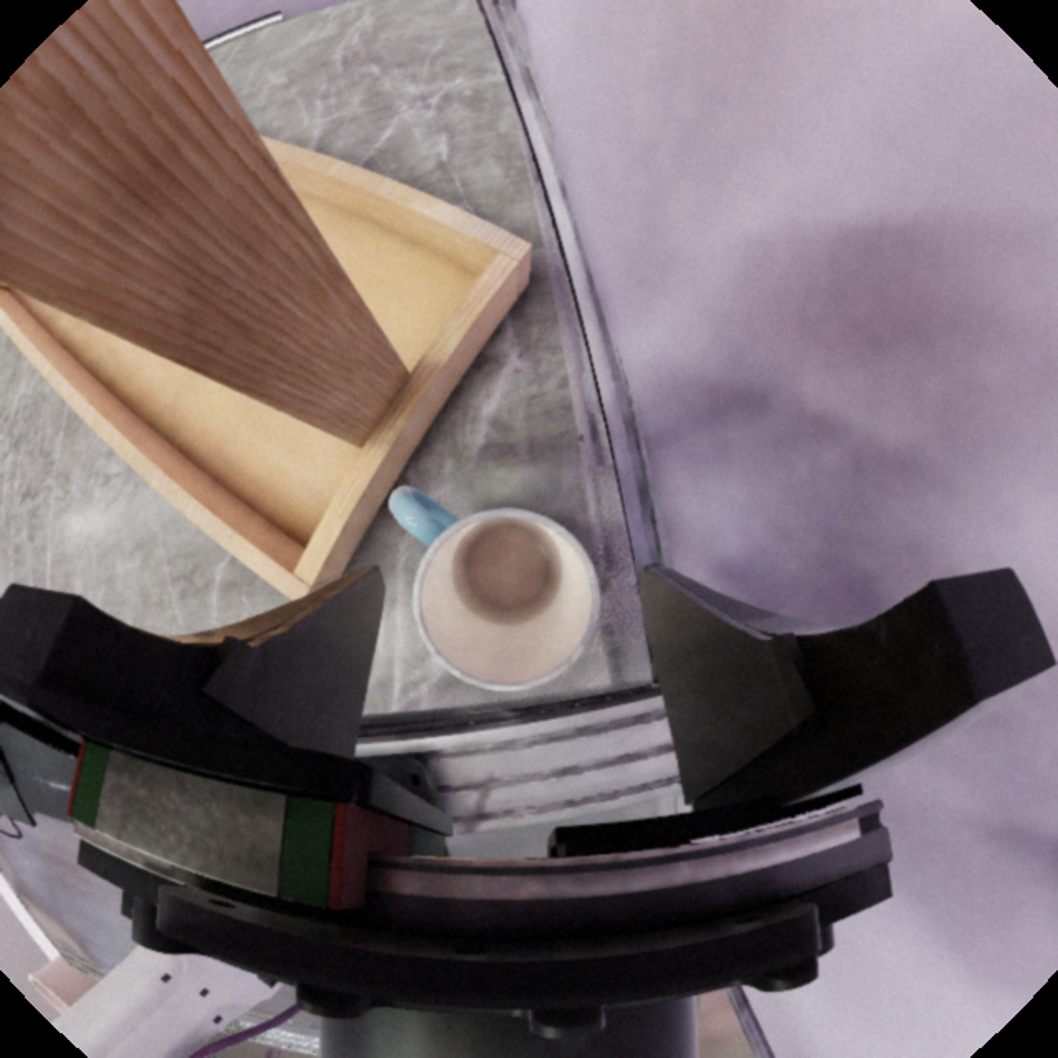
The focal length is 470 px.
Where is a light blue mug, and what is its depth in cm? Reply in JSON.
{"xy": [505, 615], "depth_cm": 28.3}
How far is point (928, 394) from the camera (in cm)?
8.0
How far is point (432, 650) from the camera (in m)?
0.184
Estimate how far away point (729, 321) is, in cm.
15.9
